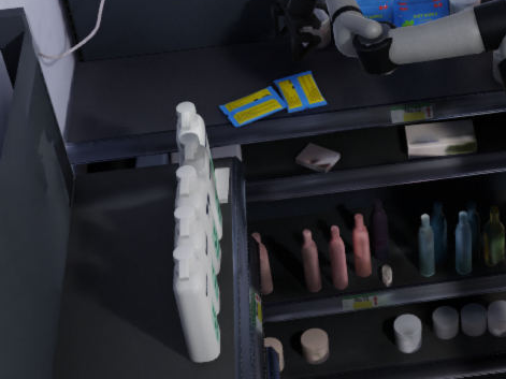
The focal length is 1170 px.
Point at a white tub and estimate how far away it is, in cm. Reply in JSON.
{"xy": [404, 325], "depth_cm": 305.1}
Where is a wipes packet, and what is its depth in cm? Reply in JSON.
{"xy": [249, 113], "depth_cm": 254.7}
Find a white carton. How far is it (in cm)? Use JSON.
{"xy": [462, 132], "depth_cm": 268.3}
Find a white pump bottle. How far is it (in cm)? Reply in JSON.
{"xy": [197, 336], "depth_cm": 194.9}
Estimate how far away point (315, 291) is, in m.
2.924
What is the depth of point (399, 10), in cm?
271.1
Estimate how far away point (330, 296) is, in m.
2.913
